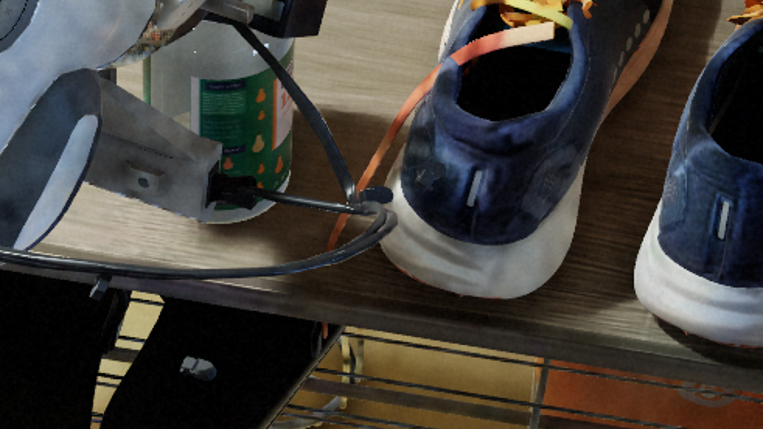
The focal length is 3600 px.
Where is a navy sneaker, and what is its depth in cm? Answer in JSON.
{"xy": [507, 167], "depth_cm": 180.2}
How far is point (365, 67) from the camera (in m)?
2.007
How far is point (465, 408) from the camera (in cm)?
234.4
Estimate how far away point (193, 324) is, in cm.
211.9
